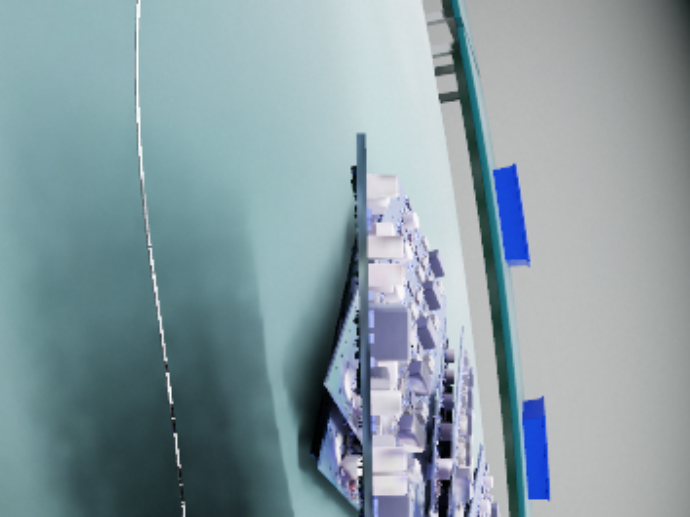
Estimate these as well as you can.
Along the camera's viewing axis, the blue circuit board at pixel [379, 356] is 10.0 cm out.
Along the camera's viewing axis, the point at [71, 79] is 11.6 cm out.
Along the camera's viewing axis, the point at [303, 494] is 19.7 cm out.
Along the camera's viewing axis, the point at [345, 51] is 34.4 cm out.
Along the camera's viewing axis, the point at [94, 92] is 12.4 cm out.
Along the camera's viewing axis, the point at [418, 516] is 23.2 cm out.
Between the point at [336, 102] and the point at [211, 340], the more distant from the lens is the point at [336, 102].
